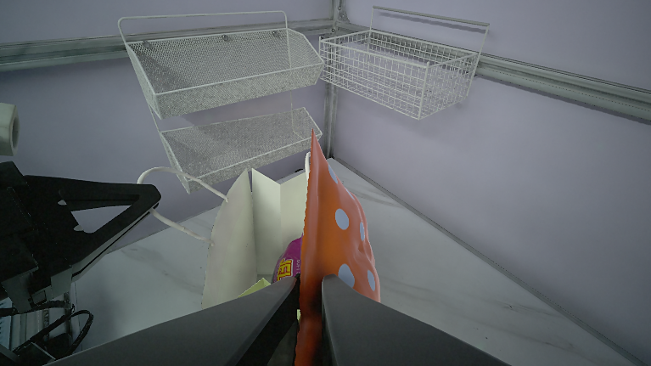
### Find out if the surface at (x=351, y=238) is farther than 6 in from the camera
No

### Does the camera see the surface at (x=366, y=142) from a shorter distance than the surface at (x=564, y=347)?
No

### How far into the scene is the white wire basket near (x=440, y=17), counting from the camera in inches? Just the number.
18.7

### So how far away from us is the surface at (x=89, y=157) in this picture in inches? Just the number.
20.7

